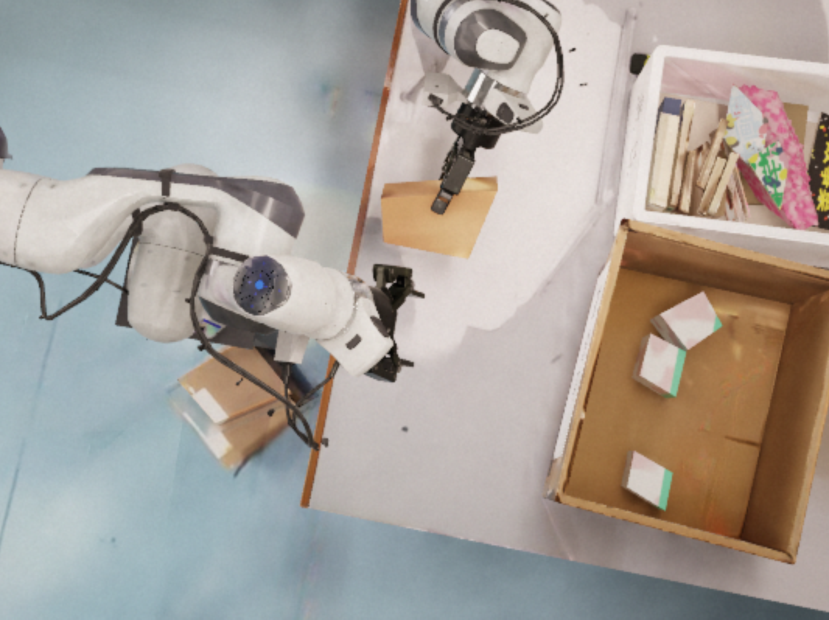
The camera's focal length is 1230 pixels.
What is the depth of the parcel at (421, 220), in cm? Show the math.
True size ~ 15.8 cm
Edges: (382, 223), (486, 217)
Size in the image = sqrt((486 - 382)**2 + (223 - 217)**2) = 104 px
Depth = focal length * true size / size in the image = 1230 * 15.8 / 104 = 186.9 cm
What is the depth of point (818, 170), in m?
1.992
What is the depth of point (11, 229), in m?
1.417
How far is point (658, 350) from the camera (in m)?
1.950
